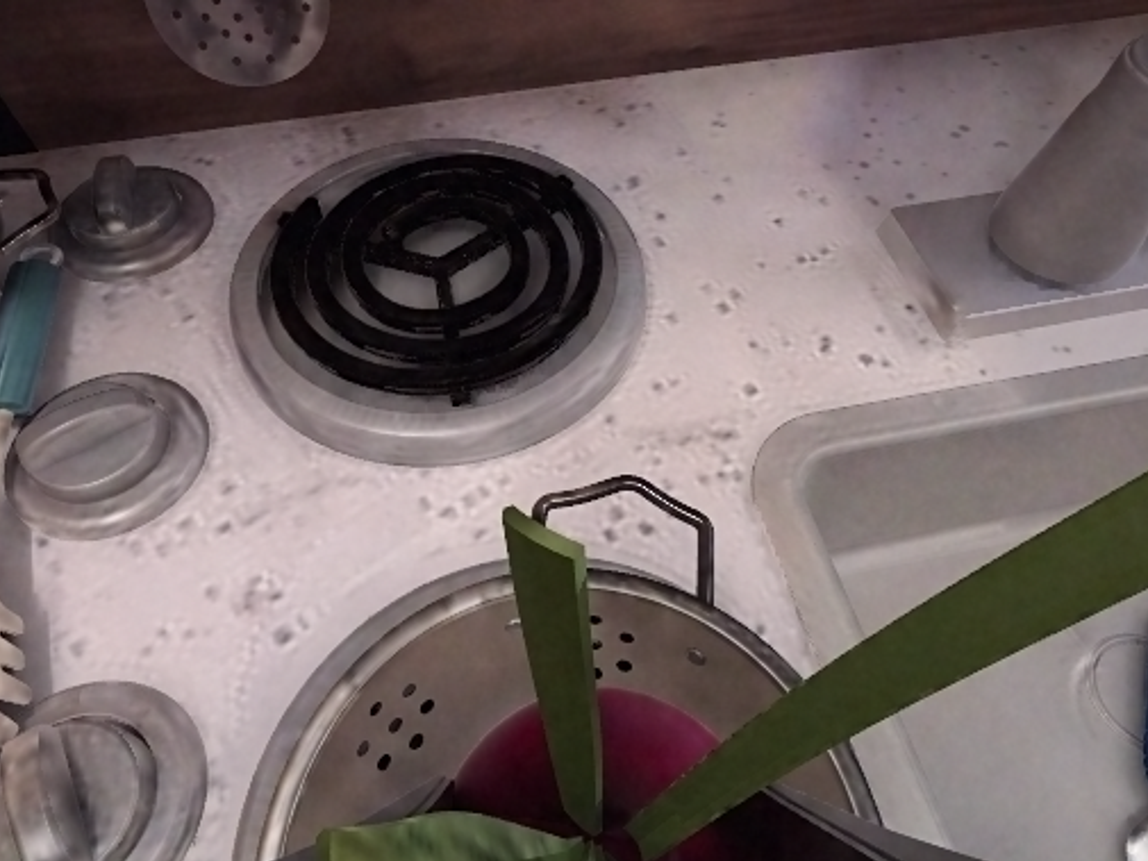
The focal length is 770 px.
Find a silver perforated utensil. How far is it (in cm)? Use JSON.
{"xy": [162, 12], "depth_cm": 20.6}
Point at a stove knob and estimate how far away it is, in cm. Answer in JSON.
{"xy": [35, 812], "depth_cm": 15.4}
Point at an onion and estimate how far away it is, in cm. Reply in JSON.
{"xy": [580, 805], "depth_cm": 8.9}
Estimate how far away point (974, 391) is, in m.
0.234
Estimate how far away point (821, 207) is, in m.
0.279
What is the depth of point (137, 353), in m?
0.242
